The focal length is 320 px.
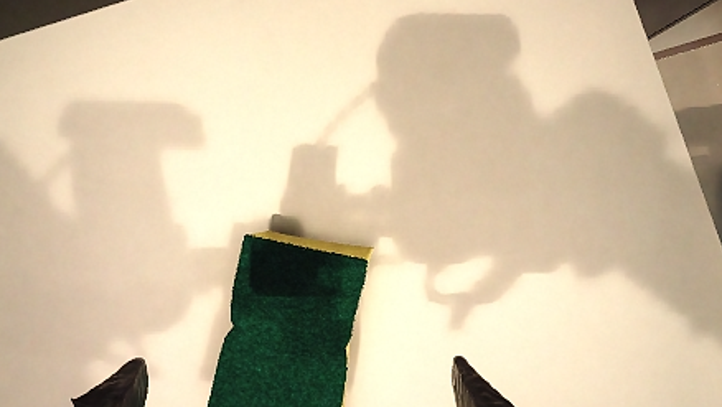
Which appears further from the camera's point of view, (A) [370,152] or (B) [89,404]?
(A) [370,152]

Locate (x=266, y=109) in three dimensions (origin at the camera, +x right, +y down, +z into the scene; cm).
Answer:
(-6.2, -6.1, 20.3)

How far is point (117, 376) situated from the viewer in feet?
0.271

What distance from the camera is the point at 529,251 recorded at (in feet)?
0.676

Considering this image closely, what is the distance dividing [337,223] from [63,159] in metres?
0.185

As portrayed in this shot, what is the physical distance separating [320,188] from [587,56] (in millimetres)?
186

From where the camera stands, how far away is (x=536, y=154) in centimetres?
20.7

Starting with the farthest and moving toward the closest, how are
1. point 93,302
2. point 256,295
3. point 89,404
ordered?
point 93,302, point 256,295, point 89,404

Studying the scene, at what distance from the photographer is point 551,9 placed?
20.9 centimetres

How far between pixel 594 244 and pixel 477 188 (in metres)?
0.077

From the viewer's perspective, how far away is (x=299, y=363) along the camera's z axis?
0.563ft

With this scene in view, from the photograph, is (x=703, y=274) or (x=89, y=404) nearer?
(x=89, y=404)

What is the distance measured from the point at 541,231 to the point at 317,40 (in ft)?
0.606

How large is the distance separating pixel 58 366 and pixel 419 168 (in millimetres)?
262

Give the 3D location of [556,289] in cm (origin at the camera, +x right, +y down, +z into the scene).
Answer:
(11.7, 5.2, 20.6)

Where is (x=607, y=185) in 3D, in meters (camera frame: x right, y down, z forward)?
(0.149, -0.011, 0.208)

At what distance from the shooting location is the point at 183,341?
19.9 centimetres

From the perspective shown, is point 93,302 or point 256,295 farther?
point 93,302

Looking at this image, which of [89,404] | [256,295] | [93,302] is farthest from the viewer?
[93,302]

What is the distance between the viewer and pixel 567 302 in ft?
0.677

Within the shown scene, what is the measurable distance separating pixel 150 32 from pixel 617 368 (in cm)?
35.9

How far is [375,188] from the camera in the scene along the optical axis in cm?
20.4

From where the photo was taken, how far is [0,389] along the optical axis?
0.196 meters
